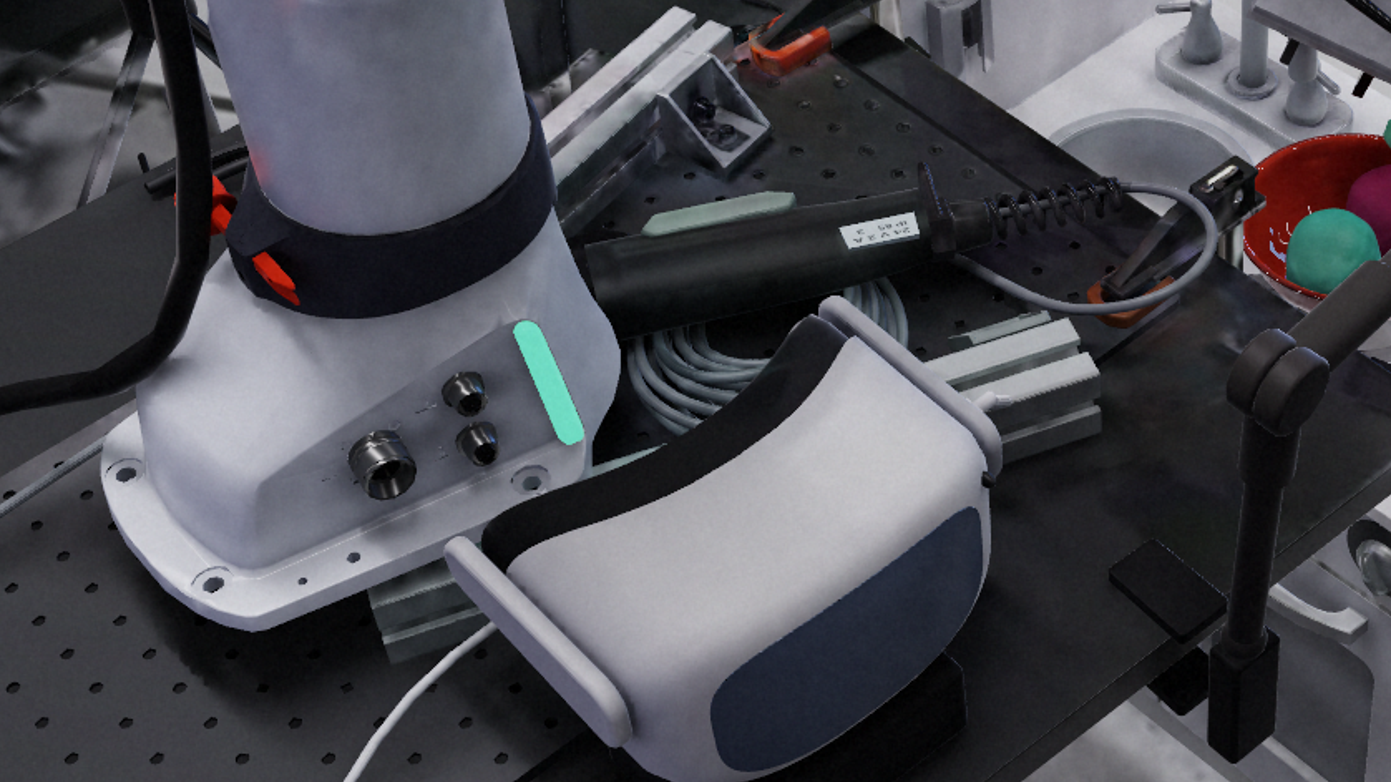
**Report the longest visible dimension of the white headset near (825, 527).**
about 198 mm

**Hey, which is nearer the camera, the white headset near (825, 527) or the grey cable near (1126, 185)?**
the white headset

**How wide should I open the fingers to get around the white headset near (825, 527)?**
about 130 mm

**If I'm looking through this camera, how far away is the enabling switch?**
about 1191 mm

